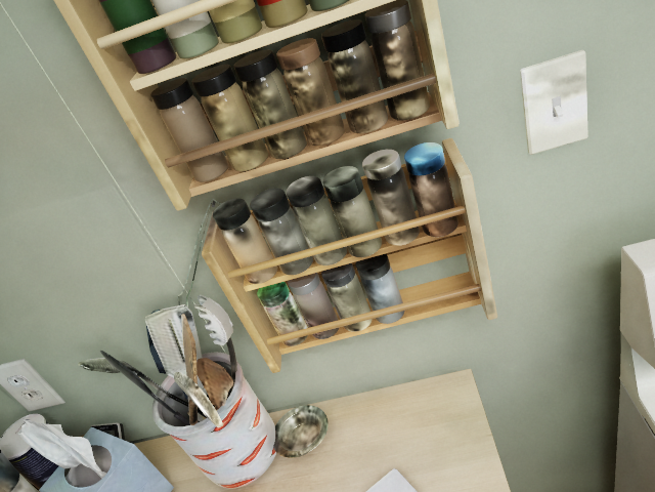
depth order the spice jar located at (316, 84) vs point (182, 379) - farther: point (182, 379)
farther from lens, the small dish located at (292, 428) or the wooden spatula located at (192, 365): small dish
distance camera to point (111, 475) (centimeters): 77.3
